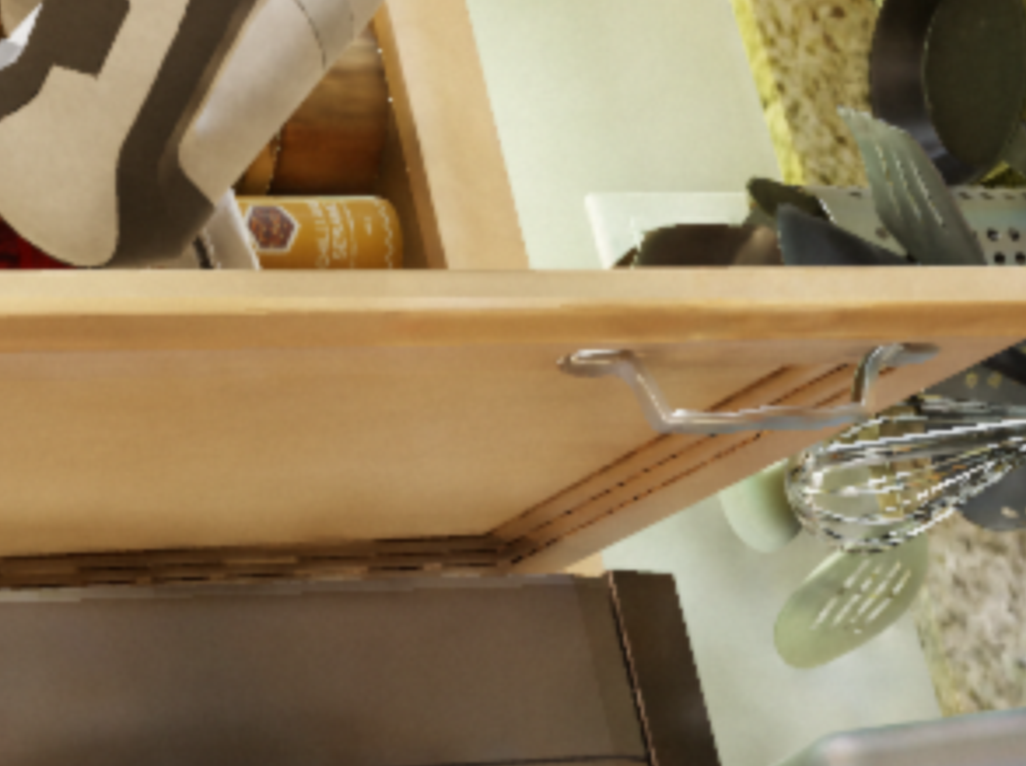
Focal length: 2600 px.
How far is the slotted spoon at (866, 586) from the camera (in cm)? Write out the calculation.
Physical size ≈ 9.7 cm
Edges: (776, 647), (927, 546)
Size in the image = √((927 − 776)² + (647 − 546)²) = 182 px
Distance from the camera = focal length × physical size ÷ size in the image = 2600 × 9.7 ÷ 182 = 138.6 cm
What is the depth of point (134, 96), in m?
0.84
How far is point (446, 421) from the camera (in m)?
0.84
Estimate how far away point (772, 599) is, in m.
1.49
